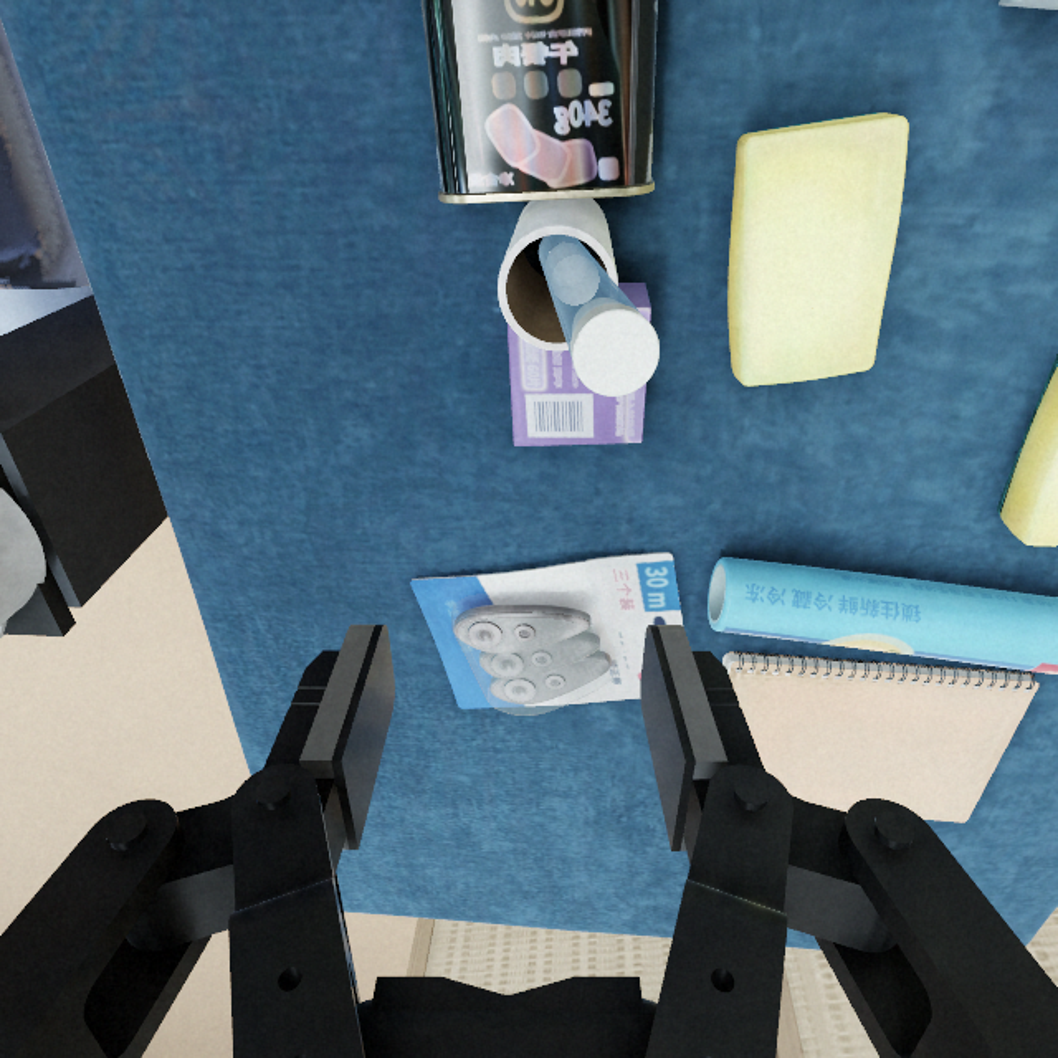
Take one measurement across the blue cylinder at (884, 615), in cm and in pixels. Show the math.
Actual size: about 4.5 cm
Edges: (880, 651), (890, 576)
Size in the image = sqrt((890 - 880)^2 + (651 - 576)^2) = 76 px
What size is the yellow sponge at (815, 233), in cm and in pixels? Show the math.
Actual size: about 11.0 cm
Edges: (806, 380), (823, 121)
Size in the image = sqrt((823 - 806)^2 + (380 - 121)^2) = 260 px
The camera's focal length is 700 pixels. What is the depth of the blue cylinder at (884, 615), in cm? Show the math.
Distance from the camera = focal length * actual size / size in the image = 700 * 4.5 / 76 = 41.4 cm
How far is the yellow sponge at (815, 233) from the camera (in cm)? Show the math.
Distance from the camera = focal length * actual size / size in the image = 700 * 11.0 / 260 = 29.6 cm
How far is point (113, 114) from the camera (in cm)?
33.5
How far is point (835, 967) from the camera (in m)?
0.104
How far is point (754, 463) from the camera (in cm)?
40.9
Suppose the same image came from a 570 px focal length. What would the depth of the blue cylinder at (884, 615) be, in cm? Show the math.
Distance from the camera = focal length * actual size / size in the image = 570 * 4.5 / 76 = 33.8 cm
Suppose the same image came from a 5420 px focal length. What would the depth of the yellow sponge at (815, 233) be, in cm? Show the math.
Distance from the camera = focal length * actual size / size in the image = 5420 * 11.0 / 260 = 229.3 cm
